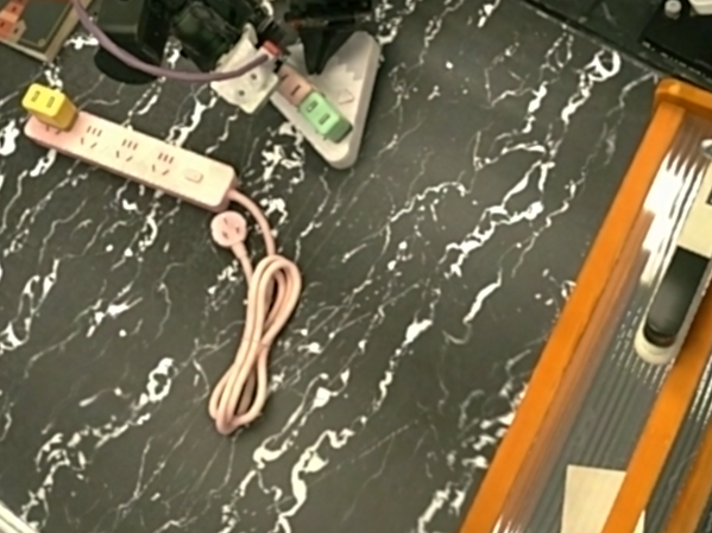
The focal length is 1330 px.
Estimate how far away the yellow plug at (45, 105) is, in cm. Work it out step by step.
Physical size ≈ 5.8 cm
Opposite edges: (24, 97), (77, 118)
Size in pixels = √((77 − 24)² + (118 − 97)²) = 57 px
Depth = focal length × physical size / size in pixels = 1330 × 5.8 / 57 = 135.3 cm
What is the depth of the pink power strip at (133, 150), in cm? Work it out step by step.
Physical size ≈ 4.6 cm
Opposite edges: (124, 176), (140, 134)
Size in pixels = √((140 − 124)² + (176 − 134)²) = 45 px
Depth = focal length × physical size / size in pixels = 1330 × 4.6 / 45 = 136.0 cm
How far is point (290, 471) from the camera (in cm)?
124.2
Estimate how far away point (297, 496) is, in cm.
123.3
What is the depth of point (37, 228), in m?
1.369
